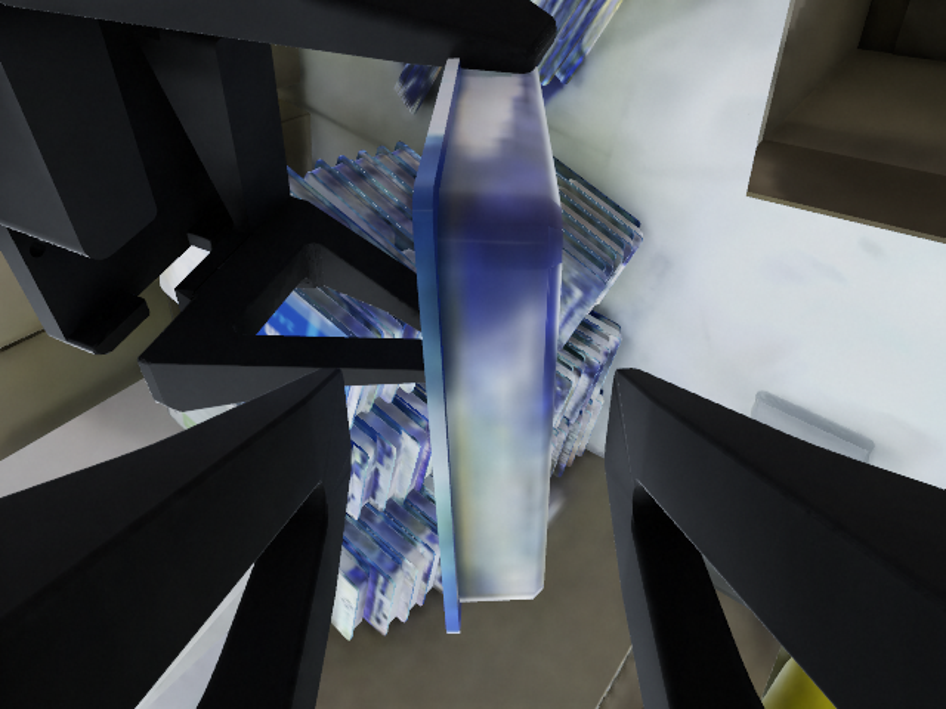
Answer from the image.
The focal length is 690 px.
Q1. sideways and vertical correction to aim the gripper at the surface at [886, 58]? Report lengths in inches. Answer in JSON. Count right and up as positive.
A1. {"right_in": 7.8, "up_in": 0.2}

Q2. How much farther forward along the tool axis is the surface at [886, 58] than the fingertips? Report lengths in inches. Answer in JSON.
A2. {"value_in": 11.4}

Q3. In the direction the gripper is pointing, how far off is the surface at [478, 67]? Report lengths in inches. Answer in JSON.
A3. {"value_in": 1.5}

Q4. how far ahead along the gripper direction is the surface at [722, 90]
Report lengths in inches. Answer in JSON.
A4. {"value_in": 13.8}

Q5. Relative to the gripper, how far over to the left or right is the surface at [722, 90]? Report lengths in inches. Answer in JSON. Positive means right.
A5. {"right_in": 5.6}

